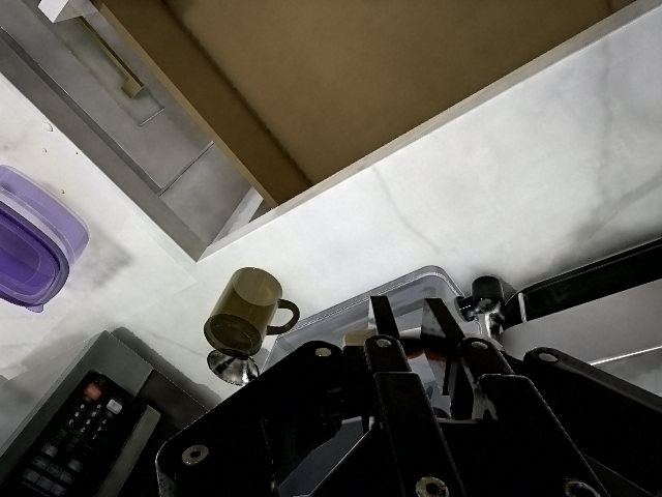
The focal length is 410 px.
Input: Hey, how wide's the amber mug?
(A) 109 millimeters (B) 199 millimeters (C) 363 millimeters (D) 664 millimeters
Output: A
Input: Any idea how far the amber mug at x=244, y=327 is from the purple plastic container at x=35, y=211?
(A) 856 millimeters (B) 155 millimeters (C) 274 millimeters (D) 485 millimeters
Output: C
